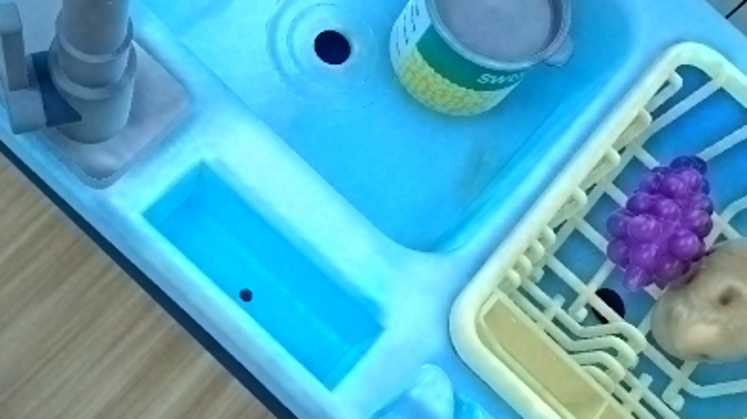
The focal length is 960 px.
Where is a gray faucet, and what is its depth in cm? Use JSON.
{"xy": [110, 163], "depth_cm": 33.6}
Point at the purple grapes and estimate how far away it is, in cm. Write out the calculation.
Position in the image: (672, 203)
Edges: (607, 232), (712, 213)
Size in the image = √((712 − 607)² + (232 − 213)²) = 107 px
Real size ≈ 4.2 cm
Depth = focal length × real size ÷ size in the image = 960 × 4.2 ÷ 107 = 37.7 cm
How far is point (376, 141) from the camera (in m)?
0.434
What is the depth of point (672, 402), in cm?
39.5
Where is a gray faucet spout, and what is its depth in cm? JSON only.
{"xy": [91, 16], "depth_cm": 26.1}
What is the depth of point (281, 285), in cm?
38.2
